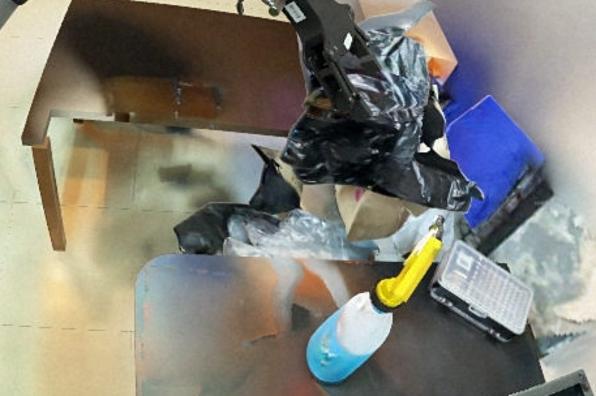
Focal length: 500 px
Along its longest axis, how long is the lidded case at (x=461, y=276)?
16.3 centimeters
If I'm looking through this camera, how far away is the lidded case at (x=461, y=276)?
71.6 centimeters
